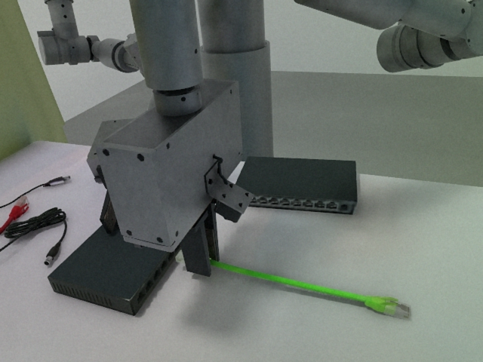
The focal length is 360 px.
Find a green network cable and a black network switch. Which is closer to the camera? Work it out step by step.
Green network cable: at (230, 268), depth ≈ 36.3 cm
Black network switch: at (327, 181), depth ≈ 47.4 cm
Compare the depths: 36.3 < 47.4
Answer: green network cable
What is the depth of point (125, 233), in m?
0.27
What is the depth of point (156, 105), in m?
0.28
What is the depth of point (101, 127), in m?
0.50
